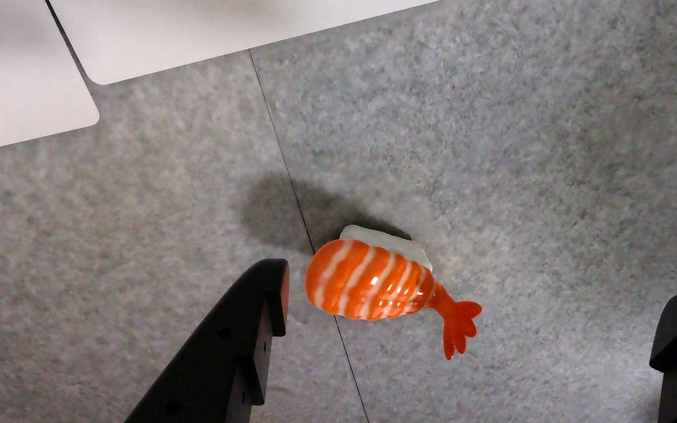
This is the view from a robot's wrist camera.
The gripper needs to line up with point (272, 195); what side-to-side move does that take in centimeters? Roughly is fine. -> 3 centimetres left
What direction, left or right, puts the gripper in line with point (37, 392)? -> Left
How far is the fingertip position from the orange shrimp sushi in centimeters? Roughly is fine. -> 4 centimetres
Along the approach direction, how far must the gripper still advance to reach point (272, 195) in centimeters? Roughly is fine. -> 4 centimetres
Along the line the hand is pointing, how far ahead of the fingertips does point (377, 207) lie in centimeters? Roughly is fine. -> 5 centimetres
